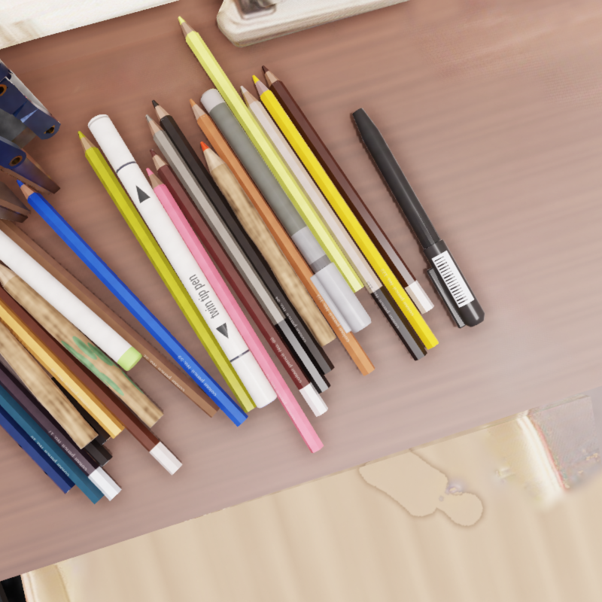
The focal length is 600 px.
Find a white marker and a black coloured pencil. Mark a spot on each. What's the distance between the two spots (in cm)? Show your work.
White marker: pixel (182, 262), depth ≈ 29.7 cm
Black coloured pencil: pixel (163, 119), depth ≈ 30.3 cm
Offset in the image plane ≈ 7.3 cm
Depth offset = 30.3 − 29.7 = 0.6 cm
Distance = √(offset in the image plane² + depth offset²) = √(7.3² + 0.6²) = 7.3 cm
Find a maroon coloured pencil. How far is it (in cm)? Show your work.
Location: (241, 287)
Edges: (150, 149), (322, 413)
Apparent size = √((322 − 150)² + (413 − 149)²) = 315 px
True size ≈ 15.9 cm
Depth = focal length × true size ÷ apparent size = 600 × 15.9 ÷ 315 = 30.3 cm
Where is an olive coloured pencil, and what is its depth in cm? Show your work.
Location: (215, 350)
Edges: (78, 131), (251, 409)
Apparent size = √((251 − 78)² + (409 − 131)²) = 327 px
True size ≈ 16.4 cm
Depth = focal length × true size ÷ apparent size = 600 × 16.4 ÷ 327 = 30.1 cm
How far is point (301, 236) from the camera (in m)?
0.300
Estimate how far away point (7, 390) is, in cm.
29.7
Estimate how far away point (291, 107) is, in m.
0.305
